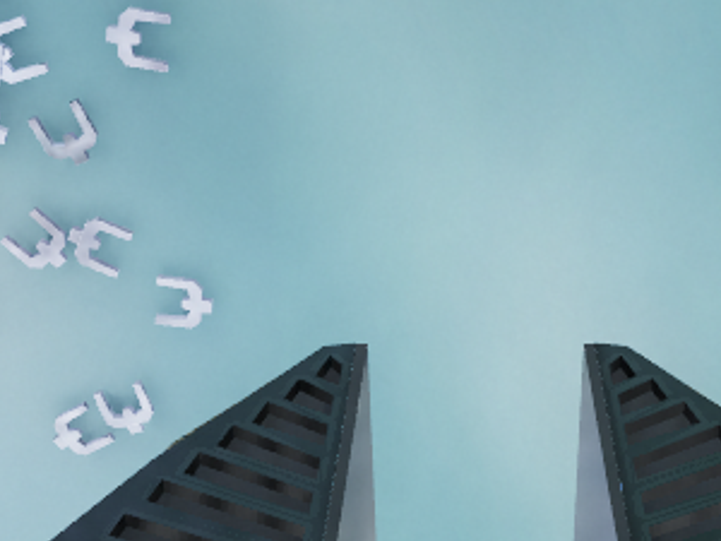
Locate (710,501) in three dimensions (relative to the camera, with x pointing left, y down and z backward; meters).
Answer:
(-0.029, 0.019, -0.109)

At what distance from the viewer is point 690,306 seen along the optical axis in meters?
0.17

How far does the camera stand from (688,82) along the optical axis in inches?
6.19

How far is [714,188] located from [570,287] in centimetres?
2.2

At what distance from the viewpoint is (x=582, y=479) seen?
13.3 centimetres

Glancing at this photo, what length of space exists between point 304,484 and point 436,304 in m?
0.06

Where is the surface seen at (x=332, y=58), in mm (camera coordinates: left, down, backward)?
(3, -24, -159)

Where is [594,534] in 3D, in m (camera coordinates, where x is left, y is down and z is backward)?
(-0.021, 0.024, -0.121)

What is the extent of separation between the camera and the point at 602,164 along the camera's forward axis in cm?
16.2

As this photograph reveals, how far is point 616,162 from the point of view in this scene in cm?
16.2

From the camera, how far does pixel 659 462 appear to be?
0.12 meters

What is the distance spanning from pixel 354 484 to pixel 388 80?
57mm

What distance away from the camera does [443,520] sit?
0.19 m

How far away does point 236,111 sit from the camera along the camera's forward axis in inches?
6.40

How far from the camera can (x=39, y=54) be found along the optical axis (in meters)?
0.16
